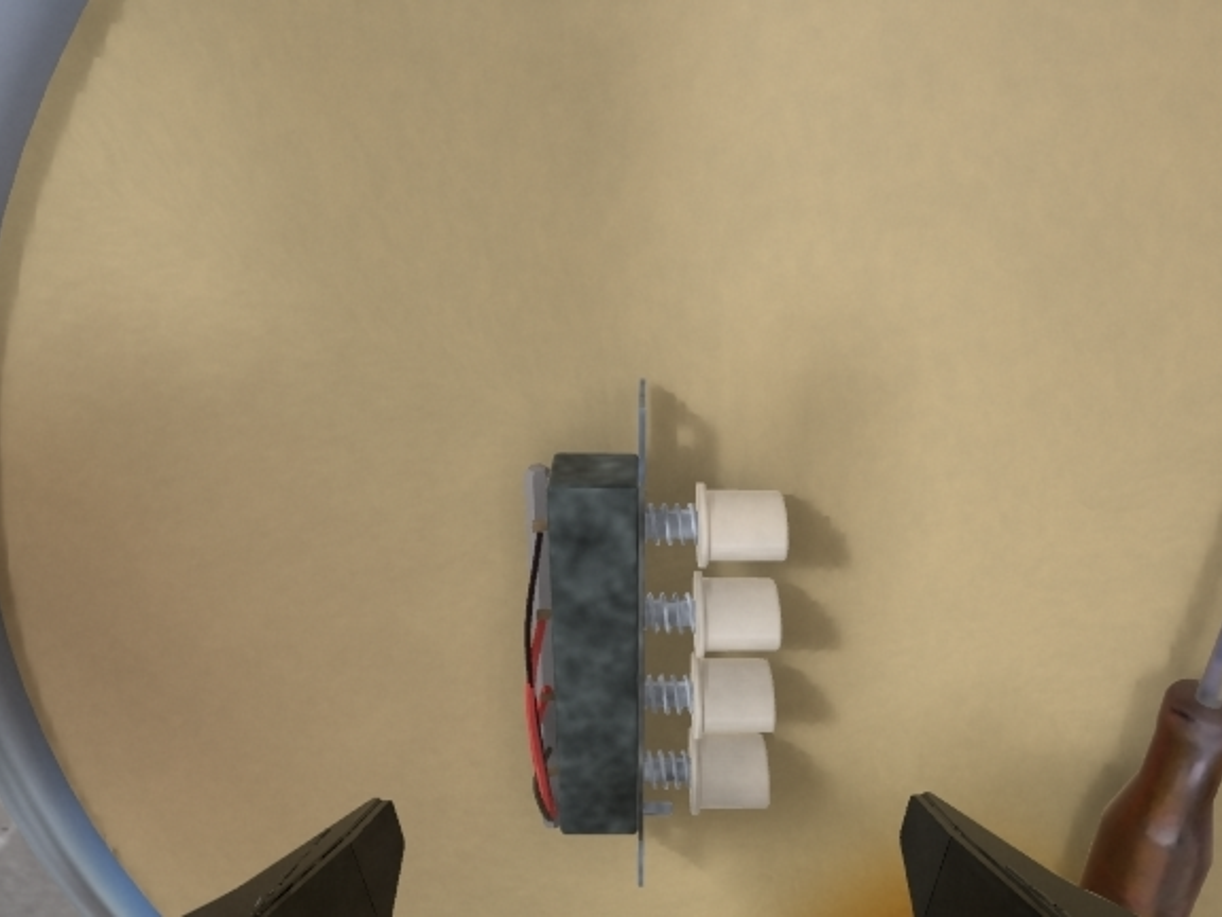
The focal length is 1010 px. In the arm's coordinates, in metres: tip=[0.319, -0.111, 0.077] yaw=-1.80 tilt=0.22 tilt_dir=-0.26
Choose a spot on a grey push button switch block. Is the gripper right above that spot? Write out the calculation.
Grey push button switch block: pixel (571, 521)
Going straight down, the gripper lands at: (649, 612)
Offset right in the picture ≈ -0.012 m
Offset up in the picture ≈ 0.022 m
Picture right, in the arm's axes = (cos(yaw), sin(yaw)) = (cos(-1.80), sin(-1.80)) = (-0.227, -0.974)
Picture up, in the arm's axes = (-sin(yaw), cos(yaw)) = (0.974, -0.227)
Move = offset right × picture right + offset up × picture up = -0.012 × (-0.227, -0.974) + 0.022 × (0.974, -0.227) = (0.024, 0.007) m
New position = tip + move = (0.319, -0.111) + (0.024, 0.007) = (0.343, -0.104) m
Distance to move = √(0.024² + 0.007²) = 0.025 m
Lined up (within 0.02 m)? 0.025 ≥ 0.02, so no
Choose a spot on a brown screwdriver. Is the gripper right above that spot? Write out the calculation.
Brown screwdriver: pixel (1140, 858)
Going straight down, the gripper lands at: (649, 612)
Offset right in the picture ≈ 0.094 m
Offset up in the picture ≈ -0.052 m
Picture right, in the arm's axes = (cos(yaw), sin(yaw)) = (cos(-1.80), sin(-1.80)) = (-0.227, -0.974)
Picture up, in the arm's axes = (-sin(yaw), cos(yaw)) = (0.974, -0.227)
Move = offset right × picture right + offset up × picture up = 0.094 × (-0.227, -0.974) + (-0.052) × (0.974, -0.227) = (-0.072, -0.080) m
New position = tip + move = (0.319, -0.111) + (-0.072, -0.080) = (0.247, -0.191) m
Distance to move = √((-0.072)² + (-0.080)²) = 0.108 m
Lined up (within 0.02 m)? 0.108 ≥ 0.02, so no
